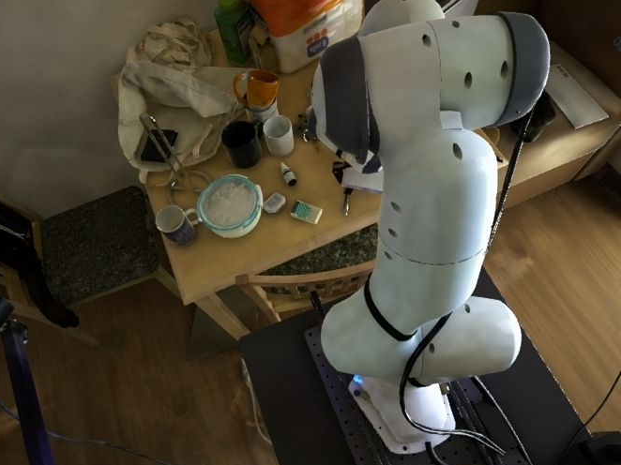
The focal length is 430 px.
I'm curious how wide the black mug at <237, 139> is.
Options: 0.10 metres | 0.05 metres | 0.07 metres
=> 0.10 metres
What's the camera's distance to the black mug at <237, 139>?
Options: 2.60 metres | 11.74 metres | 1.23 metres | 5.53 metres
=> 1.23 metres
I need the actual distance from the blue patterned mug at <169, 218> to the flat white rectangle at <567, 97>, not the on-screen one.
Options: 0.71 metres | 0.19 metres | 1.38 metres | 0.37 metres
=> 1.38 metres
Distance from the round food container at <229, 202> to the black mug at <237, 139>?
Options: 0.04 metres | 0.08 metres | 0.14 metres | 0.24 metres
=> 0.24 metres
how far away is the round food container at <229, 202> from the camera in this shot
Options: 1.10 metres | 0.76 metres
=> 1.10 metres
What's the camera's distance to the cream cloth bag at <182, 36>?
Options: 0.36 metres | 1.31 metres | 0.69 metres | 0.19 metres
=> 1.31 metres
What depth does the camera see the blue patterned mug at <169, 218> at?
Options: 0.56 metres | 1.14 metres | 0.80 metres
=> 1.14 metres
